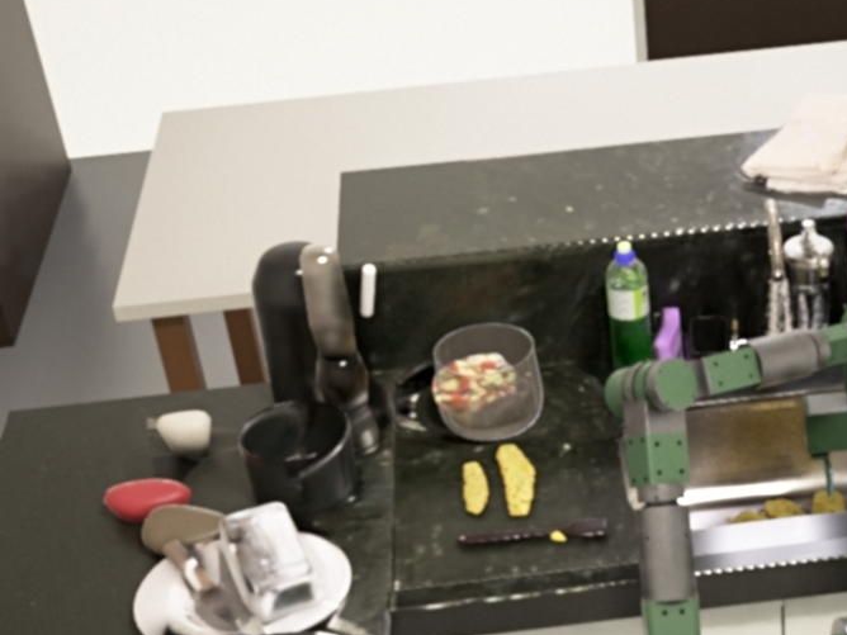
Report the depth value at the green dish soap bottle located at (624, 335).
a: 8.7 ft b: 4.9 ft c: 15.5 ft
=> a
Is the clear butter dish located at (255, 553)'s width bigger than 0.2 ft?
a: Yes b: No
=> a
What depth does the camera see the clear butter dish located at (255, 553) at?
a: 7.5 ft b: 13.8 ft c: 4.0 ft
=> a
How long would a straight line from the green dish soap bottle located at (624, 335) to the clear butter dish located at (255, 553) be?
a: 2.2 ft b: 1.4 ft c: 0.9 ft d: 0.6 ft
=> a
